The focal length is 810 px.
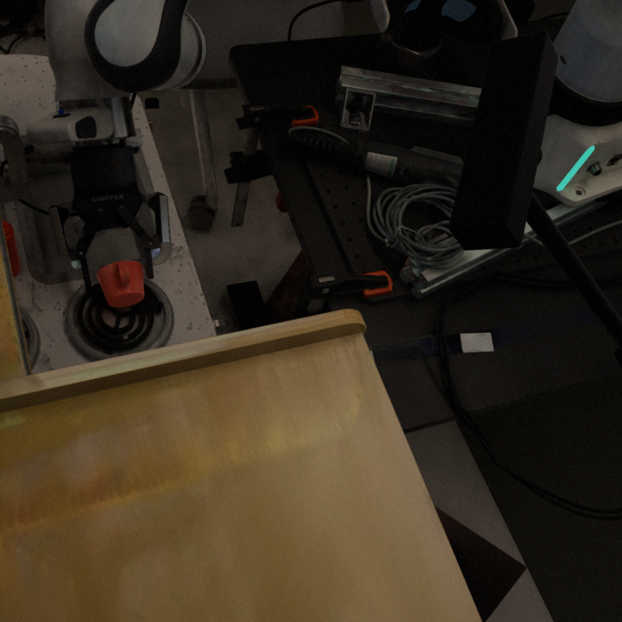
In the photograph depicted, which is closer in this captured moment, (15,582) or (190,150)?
(15,582)

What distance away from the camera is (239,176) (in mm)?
1102

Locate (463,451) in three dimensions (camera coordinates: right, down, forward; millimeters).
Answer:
(311, 286, 1649)

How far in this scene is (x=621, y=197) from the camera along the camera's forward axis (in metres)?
1.050

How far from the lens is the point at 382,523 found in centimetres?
50.0

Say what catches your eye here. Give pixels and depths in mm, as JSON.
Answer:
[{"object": "coiled grey cable", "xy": [437, 250], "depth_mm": 898}, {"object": "red cup", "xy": [129, 283], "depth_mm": 973}]

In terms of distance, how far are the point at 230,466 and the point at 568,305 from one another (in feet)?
2.063

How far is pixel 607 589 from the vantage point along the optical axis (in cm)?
155.4

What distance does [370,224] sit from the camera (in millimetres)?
976

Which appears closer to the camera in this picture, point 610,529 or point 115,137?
point 115,137

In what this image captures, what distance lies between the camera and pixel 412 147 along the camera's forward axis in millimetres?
1070

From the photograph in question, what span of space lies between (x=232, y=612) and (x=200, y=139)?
4.660 ft

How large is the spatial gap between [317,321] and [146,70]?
0.403m

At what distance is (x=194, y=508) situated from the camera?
483 mm

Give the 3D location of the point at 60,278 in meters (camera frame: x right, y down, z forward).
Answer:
(-0.323, -0.042, 1.043)

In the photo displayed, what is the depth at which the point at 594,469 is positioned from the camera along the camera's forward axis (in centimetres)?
168.1

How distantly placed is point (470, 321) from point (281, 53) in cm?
47.2

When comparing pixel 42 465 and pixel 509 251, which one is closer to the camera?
pixel 42 465
